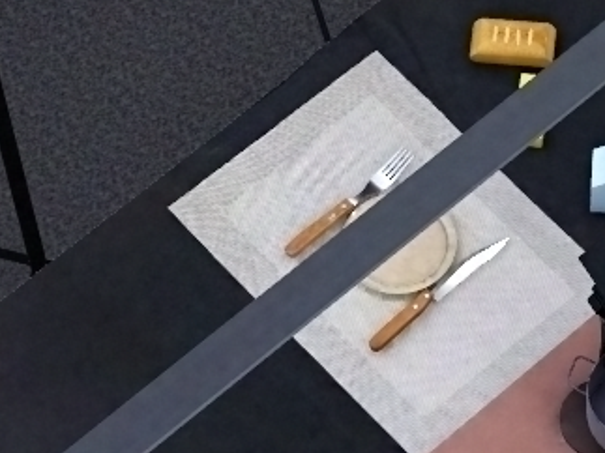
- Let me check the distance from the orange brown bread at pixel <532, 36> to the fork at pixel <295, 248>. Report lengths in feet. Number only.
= 1.2
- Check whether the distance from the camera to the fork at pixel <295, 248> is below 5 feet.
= no
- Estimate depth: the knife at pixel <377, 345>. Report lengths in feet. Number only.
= 12.7
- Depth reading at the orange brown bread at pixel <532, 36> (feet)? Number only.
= 13.2
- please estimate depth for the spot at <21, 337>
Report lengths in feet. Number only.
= 12.8
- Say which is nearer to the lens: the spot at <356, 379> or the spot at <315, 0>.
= spot at <356, 379>
